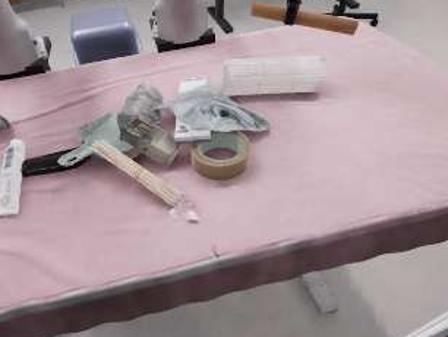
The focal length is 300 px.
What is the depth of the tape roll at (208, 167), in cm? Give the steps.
Real span ≈ 10.1 cm
Edge pixels: (191, 155), (249, 155)
Span in the image = 249 - 191 = 58 px
Distance from the camera = focal length × real span / span in the image = 300 × 10.1 / 58 = 52.2 cm
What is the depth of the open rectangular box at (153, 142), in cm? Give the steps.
Real span ≈ 10.9 cm
Edge pixels: (125, 124), (175, 156)
Span in the image = √((175 - 125)² + (156 - 124)²) = 59 px
Distance from the camera = focal length × real span / span in the image = 300 × 10.9 / 59 = 55.4 cm
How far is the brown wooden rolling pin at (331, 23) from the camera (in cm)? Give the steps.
Real span ≈ 12.2 cm
Edge pixels: (295, 17), (356, 28)
Span in the image = √((356 - 295)² + (28 - 17)²) = 62 px
Distance from the camera = focal length × real span / span in the image = 300 × 12.2 / 62 = 59.0 cm
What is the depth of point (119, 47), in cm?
100.3
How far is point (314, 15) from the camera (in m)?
0.616
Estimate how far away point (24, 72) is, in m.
0.843
